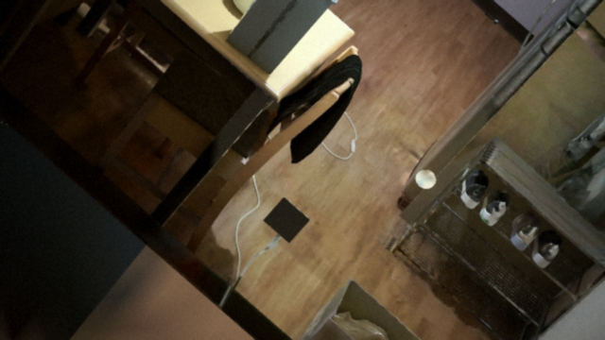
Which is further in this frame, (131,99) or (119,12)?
(119,12)

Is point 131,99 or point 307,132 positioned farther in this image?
point 131,99

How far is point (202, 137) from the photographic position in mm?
4408

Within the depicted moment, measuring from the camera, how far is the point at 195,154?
4.442 metres

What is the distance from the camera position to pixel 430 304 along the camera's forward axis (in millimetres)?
5510

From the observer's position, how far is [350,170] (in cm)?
594.2

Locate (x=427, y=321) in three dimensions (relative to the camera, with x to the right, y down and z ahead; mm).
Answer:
(525, 636, 5393)

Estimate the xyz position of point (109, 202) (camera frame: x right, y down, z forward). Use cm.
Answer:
(-68.6, 11.6, 456.1)

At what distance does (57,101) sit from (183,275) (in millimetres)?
863

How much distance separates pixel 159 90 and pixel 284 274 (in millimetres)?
983

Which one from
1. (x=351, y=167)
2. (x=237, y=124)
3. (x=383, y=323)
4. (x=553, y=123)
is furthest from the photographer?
(x=351, y=167)

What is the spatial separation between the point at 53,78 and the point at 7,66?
203 mm

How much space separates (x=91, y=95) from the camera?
5043mm

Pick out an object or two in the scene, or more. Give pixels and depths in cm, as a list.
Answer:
- black cloth (308, 93): 454.7 cm

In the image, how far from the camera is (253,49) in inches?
167.94

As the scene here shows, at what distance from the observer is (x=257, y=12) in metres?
4.199

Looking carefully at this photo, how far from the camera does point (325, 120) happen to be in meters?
4.434

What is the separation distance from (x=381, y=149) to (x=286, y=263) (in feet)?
4.632
